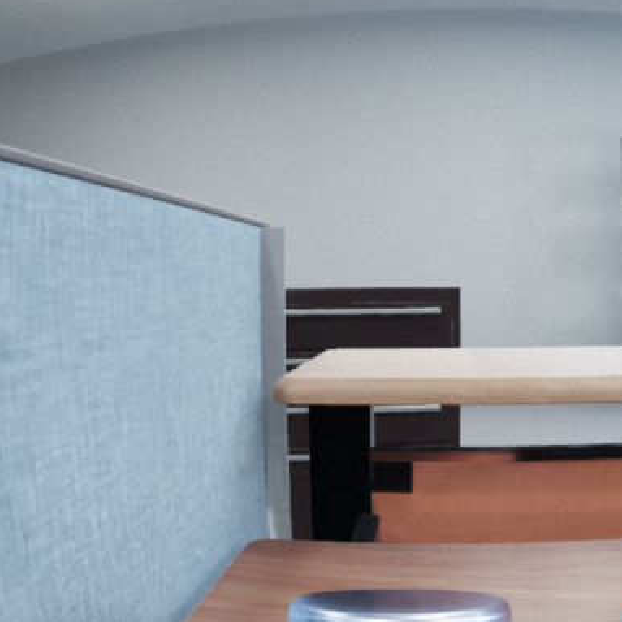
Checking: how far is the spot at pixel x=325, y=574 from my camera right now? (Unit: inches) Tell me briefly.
The spot at pixel x=325, y=574 has a depth from the camera of 14.5 inches.
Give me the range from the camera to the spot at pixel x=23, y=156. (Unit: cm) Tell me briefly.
The camera is separated from the spot at pixel x=23, y=156 by 21.7 centimetres.
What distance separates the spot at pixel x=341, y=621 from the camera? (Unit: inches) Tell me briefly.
The range from the camera to the spot at pixel x=341, y=621 is 7.9 inches.
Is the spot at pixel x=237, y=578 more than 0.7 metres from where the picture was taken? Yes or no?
No.
